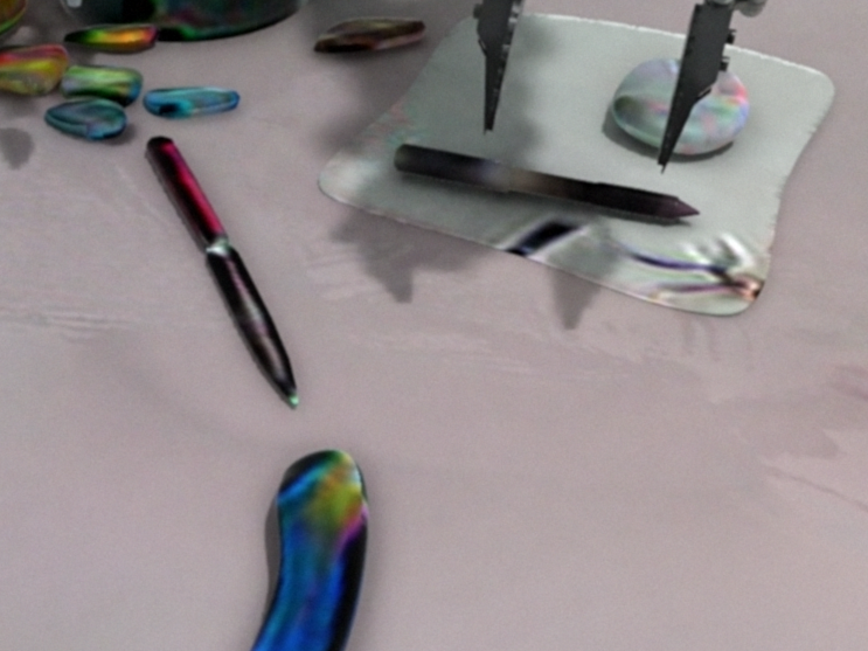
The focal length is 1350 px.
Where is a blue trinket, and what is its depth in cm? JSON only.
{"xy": [318, 568], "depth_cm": 41.7}
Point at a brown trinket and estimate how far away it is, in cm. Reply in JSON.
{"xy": [332, 37], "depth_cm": 71.4}
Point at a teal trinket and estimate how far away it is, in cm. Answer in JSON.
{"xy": [101, 126], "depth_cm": 63.3}
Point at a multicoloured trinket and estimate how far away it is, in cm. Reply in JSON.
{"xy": [43, 68], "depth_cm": 66.5}
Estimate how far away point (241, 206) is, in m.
0.601
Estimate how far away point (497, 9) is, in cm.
48.3
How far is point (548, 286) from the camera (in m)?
0.562
